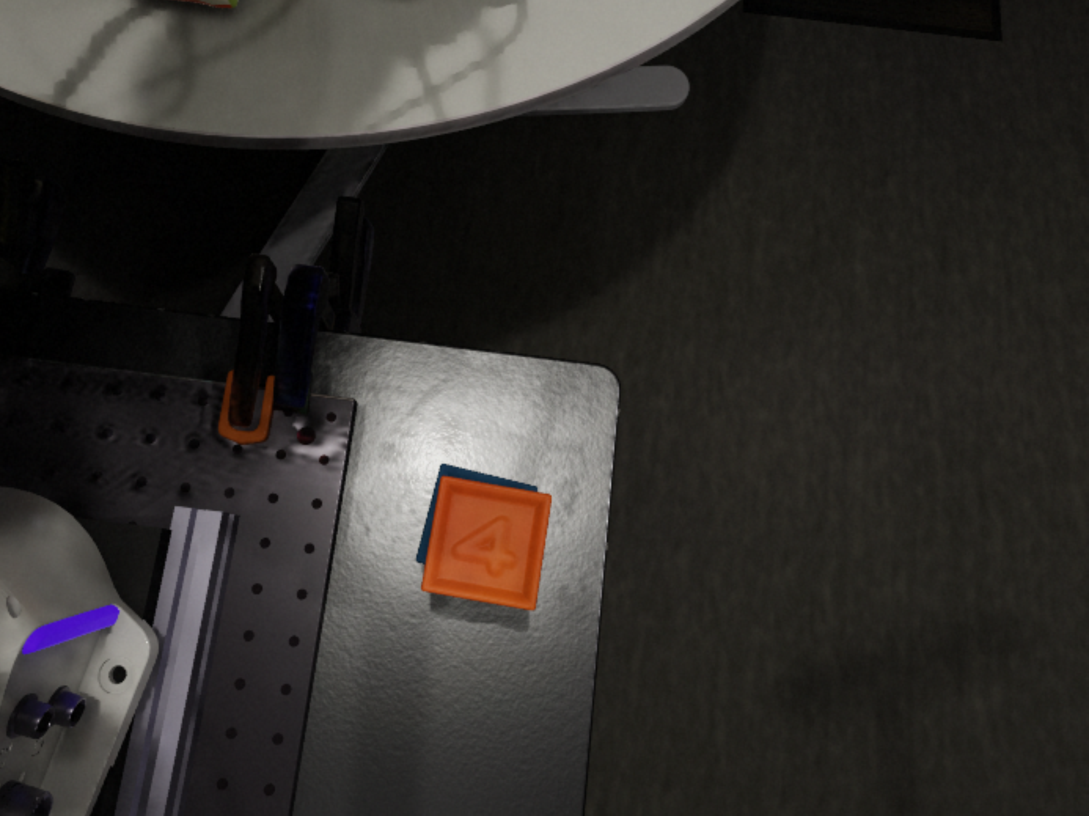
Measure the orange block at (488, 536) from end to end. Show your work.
True size ≈ 5.3 cm
Edge pixels: (477, 600), (498, 485)
Size in pixels = √((498 - 477)² + (600 - 485)²) = 117 px
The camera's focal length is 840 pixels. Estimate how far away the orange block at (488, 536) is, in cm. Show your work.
Distance = focal length × true size / size in pixels = 840 × 5.3 / 117 = 38.1 cm
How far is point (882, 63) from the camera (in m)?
1.455
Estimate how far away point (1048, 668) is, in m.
1.196
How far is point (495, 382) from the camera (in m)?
0.519
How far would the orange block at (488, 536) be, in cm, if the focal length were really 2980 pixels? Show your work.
Distance = focal length × true size / size in pixels = 2980 × 5.3 / 117 = 135.0 cm
